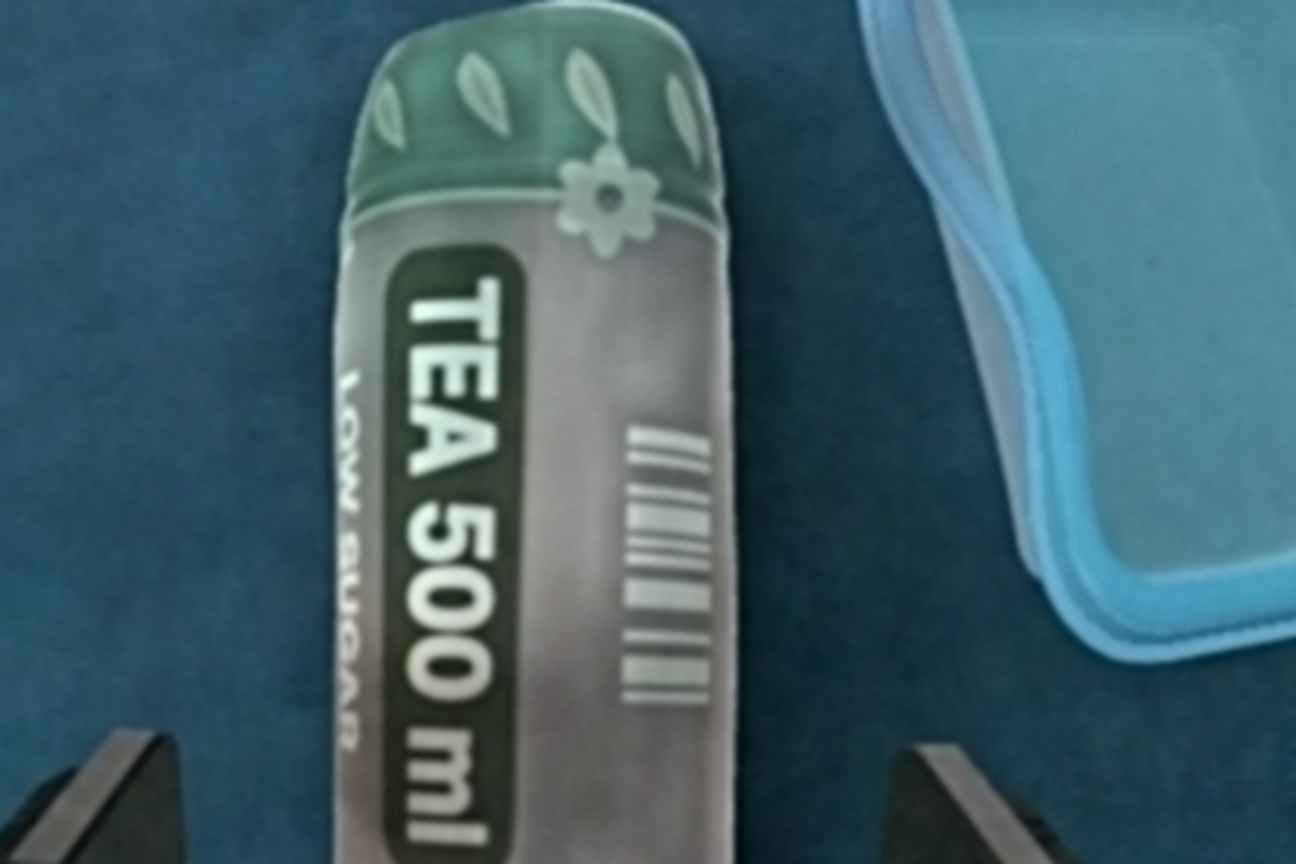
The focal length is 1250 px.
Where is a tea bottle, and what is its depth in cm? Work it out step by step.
Position in the image: (505, 493)
Edge pixels: (338, 532), (731, 532)
Apparent size = 731 - 338 = 393 px
Real size ≈ 5.4 cm
Depth = focal length × real size / apparent size = 1250 × 5.4 / 393 = 17.2 cm
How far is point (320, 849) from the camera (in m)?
0.207
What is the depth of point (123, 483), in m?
0.219
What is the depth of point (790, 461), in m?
0.218
